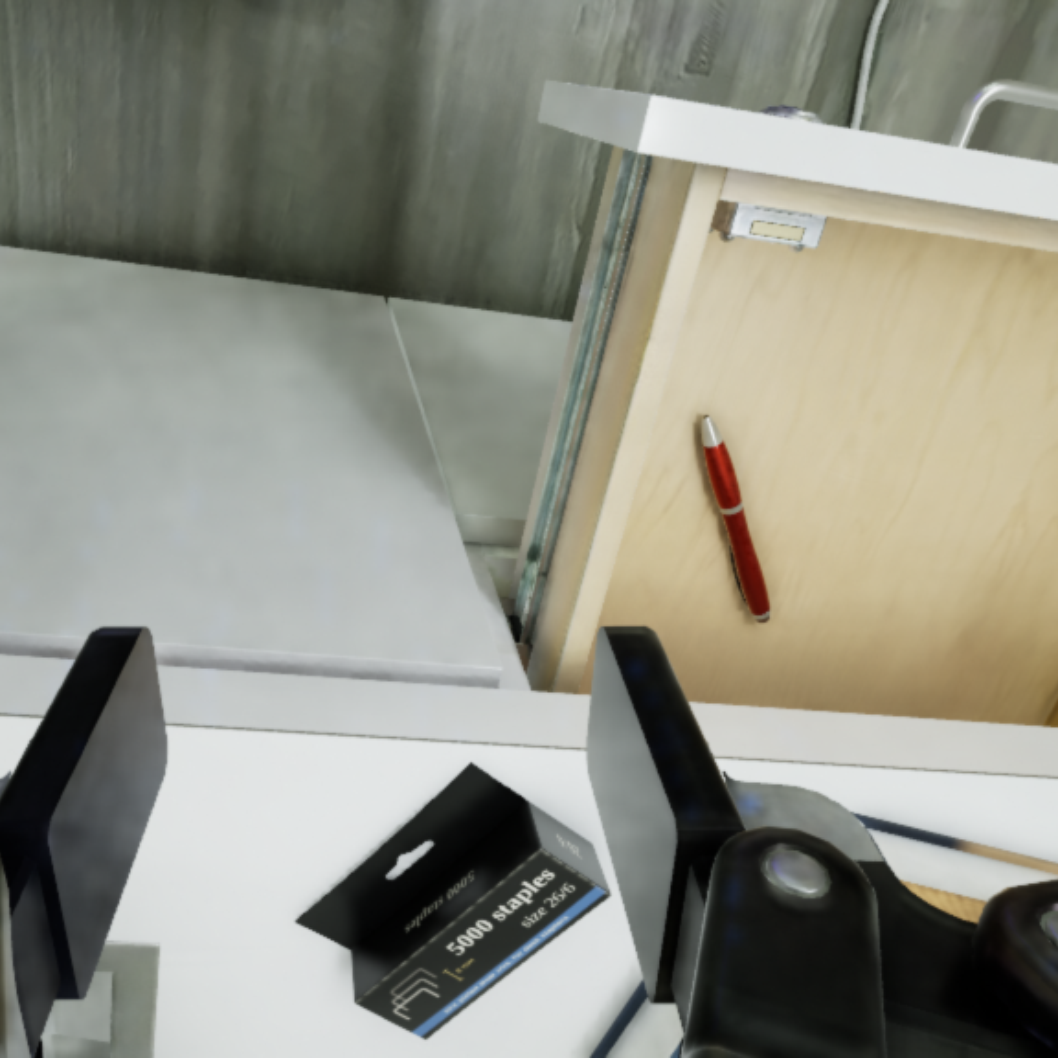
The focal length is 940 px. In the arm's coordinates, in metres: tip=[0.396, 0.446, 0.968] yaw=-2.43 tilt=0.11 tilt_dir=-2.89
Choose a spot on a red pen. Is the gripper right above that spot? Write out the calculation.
Red pen: at (719, 450)
Going straight down, the gripper lands at: (312, 121)
Gap right in the picture ~ 0.198 m
Gap up in the picture ~ -0.113 m
Picture right, in the arm's axes = (cos(yaw), sin(yaw)) = (cos(-2.43), sin(-2.43)) = (-0.757, -0.653)
Picture up, in the arm's axes = (-sin(yaw), cos(yaw)) = (0.653, -0.757)
Move = gap right * picture right + gap up * picture up = 0.198 * (-0.757, -0.653) + (-0.113) * (0.653, -0.757) = (-0.224, -0.044) m
Goal = tip + move = (0.396, 0.446) + (-0.224, -0.044) = (0.172, 0.402) m
Length of the move = sqrt((-0.224)**2 + (-0.044)**2) = 0.228 m
Lined up (within 0.02 m)? 0.228 >= 0.02, so no
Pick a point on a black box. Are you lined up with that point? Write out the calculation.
Black box: at (483, 838)
Going straight down, the gripper lands at: (312, 121)
Gap right in the picture ~ 0.054 m
Gap up in the picture ~ -0.221 m
Picture right, in the arm's axes = (cos(yaw), sin(yaw)) = (cos(-2.43), sin(-2.43)) = (-0.757, -0.653)
Picture up, in the arm's axes = (-sin(yaw), cos(yaw)) = (0.653, -0.757)
Move = gap right * picture right + gap up * picture up = 0.054 * (-0.757, -0.653) + (-0.221) * (0.653, -0.757) = (-0.185, 0.132) m
Goal = tip + move = (0.396, 0.446) + (-0.185, 0.132) = (0.211, 0.578) m
Length of the move = sqrt((-0.185)**2 + 0.132**2) = 0.227 m
Lined up (within 0.02 m)? 0.227 >= 0.02, so no
